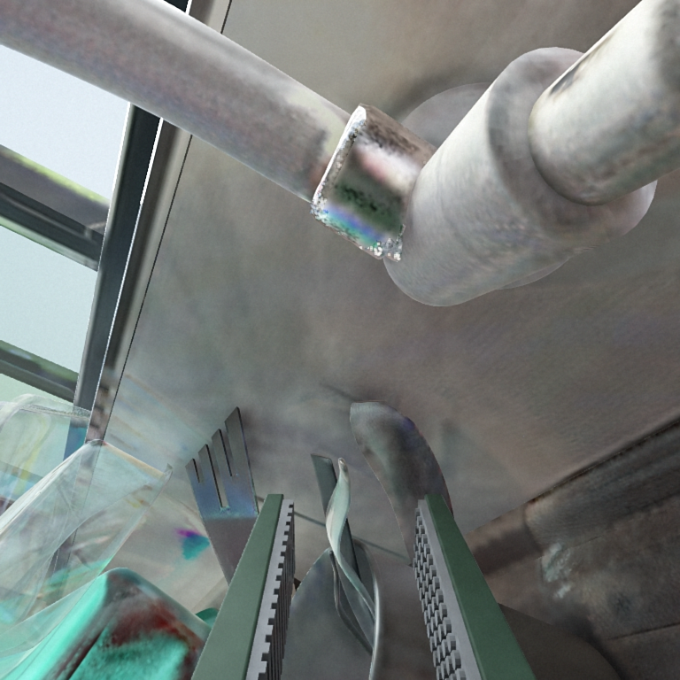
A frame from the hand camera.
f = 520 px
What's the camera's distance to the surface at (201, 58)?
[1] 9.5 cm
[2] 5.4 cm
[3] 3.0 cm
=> 1
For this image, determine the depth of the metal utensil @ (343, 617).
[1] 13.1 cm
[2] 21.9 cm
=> 2
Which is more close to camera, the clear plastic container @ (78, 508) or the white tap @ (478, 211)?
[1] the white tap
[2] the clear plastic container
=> 1
